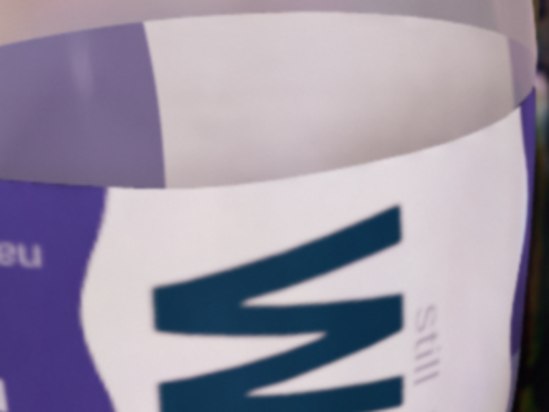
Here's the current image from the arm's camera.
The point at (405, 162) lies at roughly 10.8 cm from the camera.
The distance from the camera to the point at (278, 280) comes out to 10.6 cm.
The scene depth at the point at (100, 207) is 10.2 cm.
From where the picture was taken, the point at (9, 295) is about 10.5 cm away.
